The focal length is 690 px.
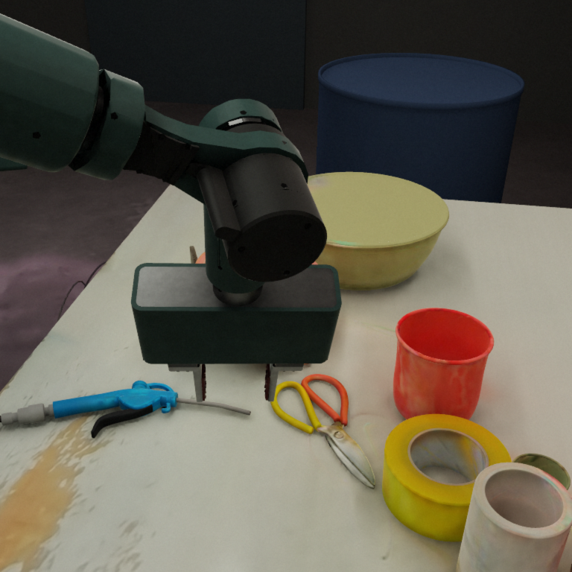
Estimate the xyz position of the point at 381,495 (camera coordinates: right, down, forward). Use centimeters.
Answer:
(10.6, 23.3, 76.2)

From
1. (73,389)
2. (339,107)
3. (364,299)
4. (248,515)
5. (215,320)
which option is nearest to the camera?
(215,320)

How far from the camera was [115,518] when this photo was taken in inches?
28.81

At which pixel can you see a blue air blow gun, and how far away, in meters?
(141, 400), 0.868 meters

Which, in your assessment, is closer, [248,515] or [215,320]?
[215,320]

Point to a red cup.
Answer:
(451,380)

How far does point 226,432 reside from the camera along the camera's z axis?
846mm

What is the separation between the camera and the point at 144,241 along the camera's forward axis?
1285mm

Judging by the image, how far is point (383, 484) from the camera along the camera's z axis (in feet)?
2.488

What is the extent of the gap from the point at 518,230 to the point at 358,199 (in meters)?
0.362

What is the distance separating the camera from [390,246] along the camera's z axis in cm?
105.1

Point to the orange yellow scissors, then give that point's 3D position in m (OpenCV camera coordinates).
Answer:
[339, 437], at (0.065, 0.183, 0.829)

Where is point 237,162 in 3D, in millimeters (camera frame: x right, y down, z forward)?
(-26, -65, 362)

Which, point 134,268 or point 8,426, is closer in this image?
point 8,426

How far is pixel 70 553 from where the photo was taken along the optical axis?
2.272 ft

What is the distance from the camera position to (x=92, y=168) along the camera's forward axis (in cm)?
32.4

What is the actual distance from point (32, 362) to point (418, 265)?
62.0 centimetres

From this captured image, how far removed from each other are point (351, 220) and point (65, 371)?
50.3cm

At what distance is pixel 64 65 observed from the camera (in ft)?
0.964

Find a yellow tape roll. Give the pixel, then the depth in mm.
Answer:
(418,497), 692 mm

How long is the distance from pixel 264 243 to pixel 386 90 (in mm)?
1672
